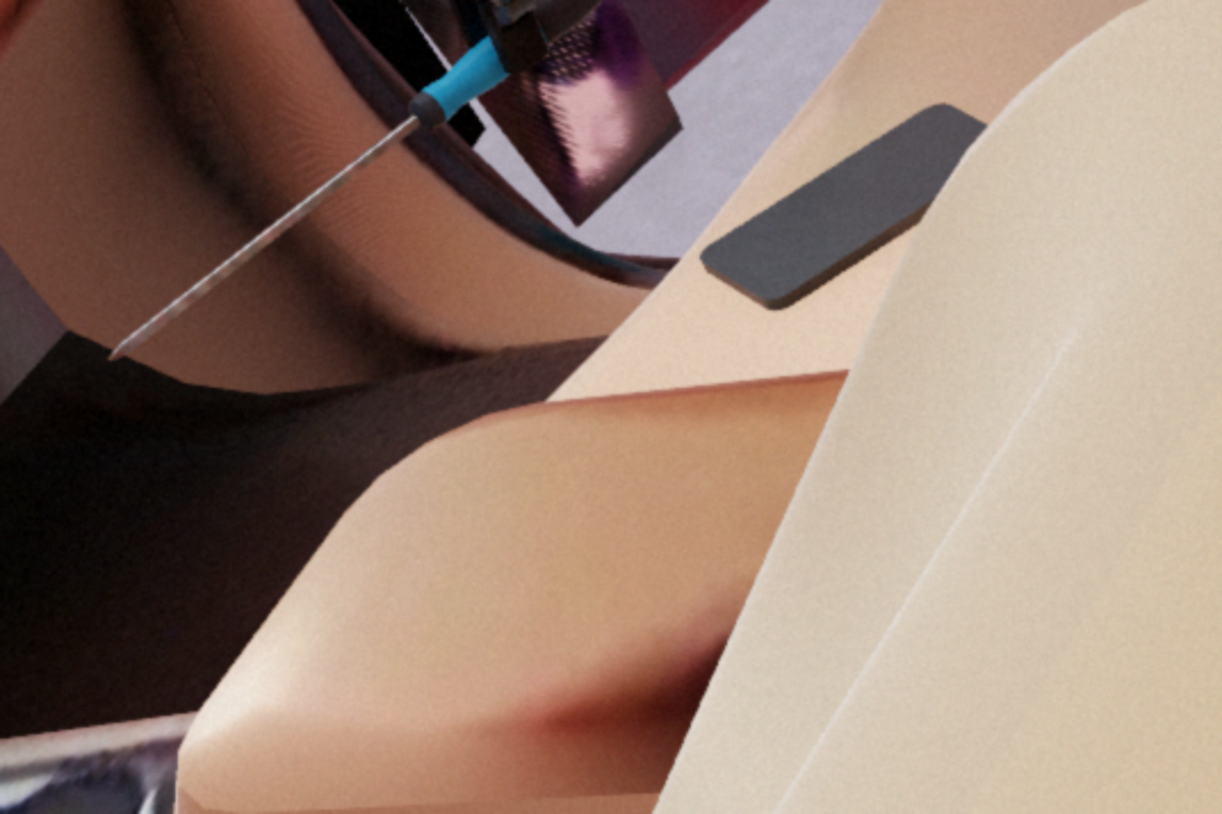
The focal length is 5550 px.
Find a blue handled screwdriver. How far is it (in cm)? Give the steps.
Pixel: (470, 83)
Edge pixels: (123, 355), (496, 57)
Size in pixels = sqrt((496 - 123)**2 + (355 - 57)**2) = 477 px
Real size ~ 21.8 cm
Depth = focal length * real size / size in pixels = 5550 * 21.8 / 477 = 253.6 cm
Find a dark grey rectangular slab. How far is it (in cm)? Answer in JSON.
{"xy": [828, 222], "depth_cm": 219.1}
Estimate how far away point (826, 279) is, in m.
2.16
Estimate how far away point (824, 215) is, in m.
2.20
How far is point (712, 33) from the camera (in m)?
3.03
